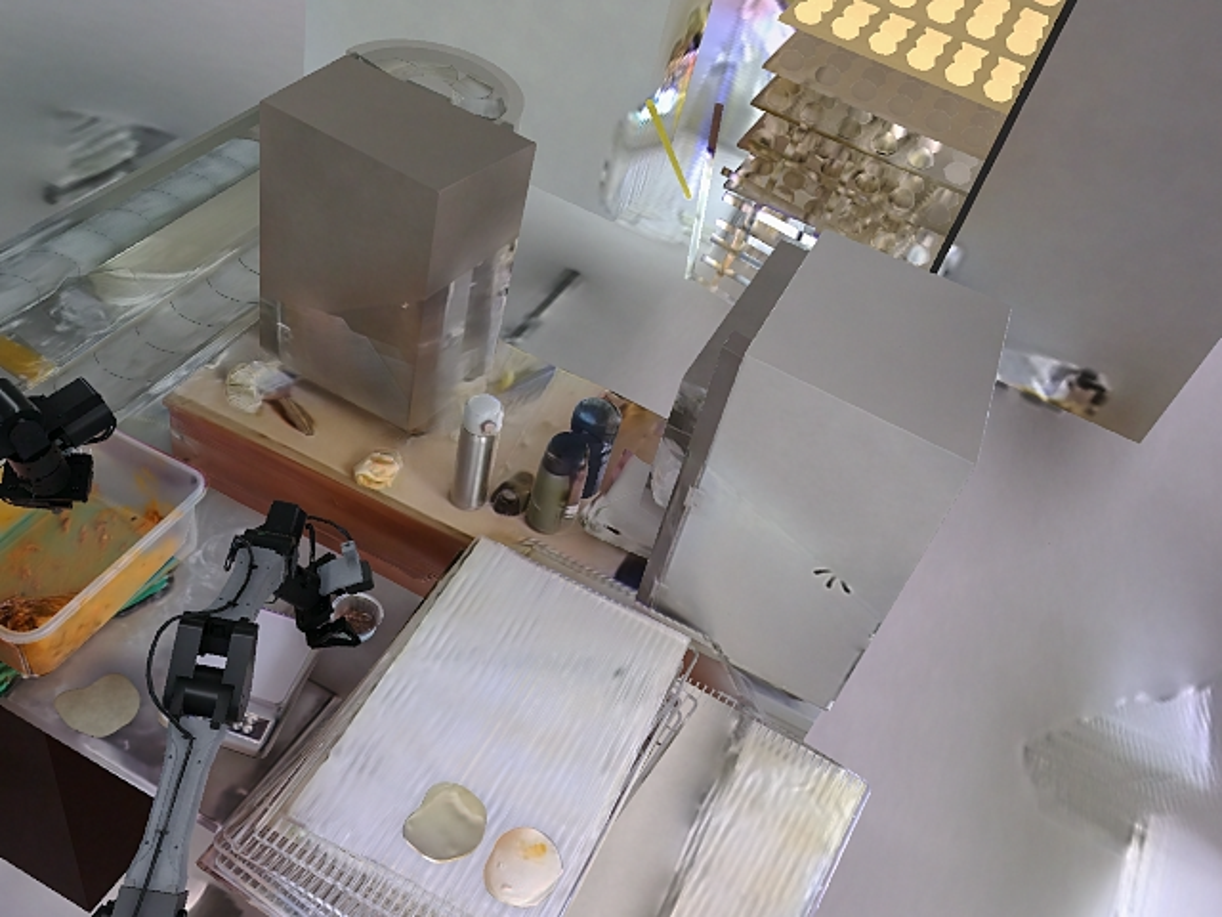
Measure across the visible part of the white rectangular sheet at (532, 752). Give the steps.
Actual size ≈ 38.3 cm
Opposite edges: (378, 676), (618, 795)
Size in pixels = √((618 - 378)² + (795 - 676)²) = 268 px
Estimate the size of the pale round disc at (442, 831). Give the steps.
Actual size ≈ 10.8 cm
Opposite edges: (423, 857), (472, 792)
Size in pixels = √((472 - 423)² + (857 - 792)²) = 81 px
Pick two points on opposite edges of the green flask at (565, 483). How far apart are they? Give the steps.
Actual size ≈ 8.3 cm
Opposite edges: (536, 476), (584, 488)
Size in pixels = √((584 - 536)² + (488 - 476)²) = 49 px
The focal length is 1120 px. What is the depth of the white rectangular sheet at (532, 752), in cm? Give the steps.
Distance from the camera = focal length · actual size / size in pixels = 1120 · 38.3 / 268 = 160.1 cm
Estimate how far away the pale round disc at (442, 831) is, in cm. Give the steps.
Distance from the camera = focal length · actual size / size in pixels = 1120 · 10.8 / 81 = 149.3 cm
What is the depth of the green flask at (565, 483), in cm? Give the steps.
Distance from the camera = focal length · actual size / size in pixels = 1120 · 8.3 / 49 = 189.7 cm
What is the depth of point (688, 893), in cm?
164.8
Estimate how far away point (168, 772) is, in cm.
132.0
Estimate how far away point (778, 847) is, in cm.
173.2
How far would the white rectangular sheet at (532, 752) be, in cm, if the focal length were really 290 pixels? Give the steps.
Distance from the camera = focal length · actual size / size in pixels = 290 · 38.3 / 268 = 41.4 cm
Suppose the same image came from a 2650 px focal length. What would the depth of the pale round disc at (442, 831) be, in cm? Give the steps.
Distance from the camera = focal length · actual size / size in pixels = 2650 · 10.8 / 81 = 353.3 cm
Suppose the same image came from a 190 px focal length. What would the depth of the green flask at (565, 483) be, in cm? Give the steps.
Distance from the camera = focal length · actual size / size in pixels = 190 · 8.3 / 49 = 32.2 cm
